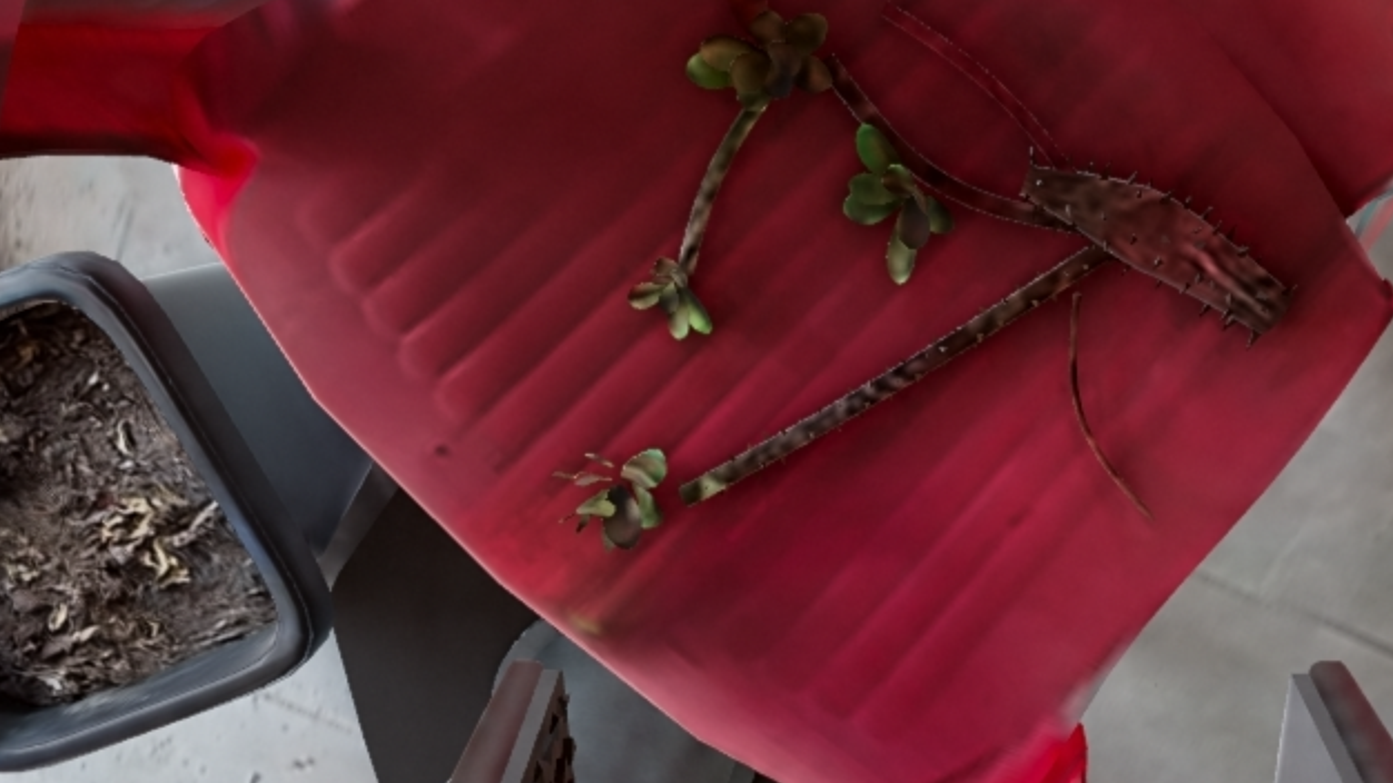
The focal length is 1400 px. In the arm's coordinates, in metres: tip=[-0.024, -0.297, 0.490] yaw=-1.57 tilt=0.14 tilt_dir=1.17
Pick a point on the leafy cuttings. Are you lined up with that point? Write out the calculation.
Leafy cuttings: at (877, 196)
Going straight down, the gripper lands at: (1023, 133)
Error right in the picture: about -0.057 m
Error up in the picture: about -0.024 m
Picture right, in the arm's axes = (cos(yaw), sin(yaw)) = (cos(-1.57), sin(-1.57)) = (0.001, -1.000)
Picture up, in the arm's axes = (-sin(yaw), cos(yaw)) = (1.000, 0.001)
Move = error right * picture right + error up * picture up = -0.057 * (0.001, -1.000) + (-0.024) * (1.000, 0.001) = (-0.024, 0.057) m
Target = tip + move = (-0.024, -0.297) + (-0.024, 0.057) = (-0.048, -0.240) m
Length of the move = sqrt((-0.024)^2 + 0.057^2) = 0.062 m
Lined up (within 0.02 m)? 0.062 >= 0.02, so no
